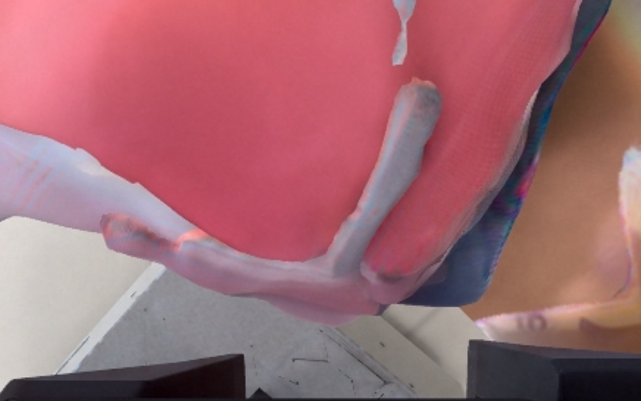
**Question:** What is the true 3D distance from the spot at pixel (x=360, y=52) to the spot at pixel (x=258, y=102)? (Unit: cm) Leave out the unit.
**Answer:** 3.2

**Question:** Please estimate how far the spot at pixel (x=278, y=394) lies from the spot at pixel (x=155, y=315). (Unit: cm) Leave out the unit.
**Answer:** 18.5

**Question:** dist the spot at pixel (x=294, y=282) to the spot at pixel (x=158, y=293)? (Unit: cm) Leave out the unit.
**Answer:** 96.6

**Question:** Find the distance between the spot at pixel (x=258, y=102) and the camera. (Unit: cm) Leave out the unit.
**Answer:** 28.4

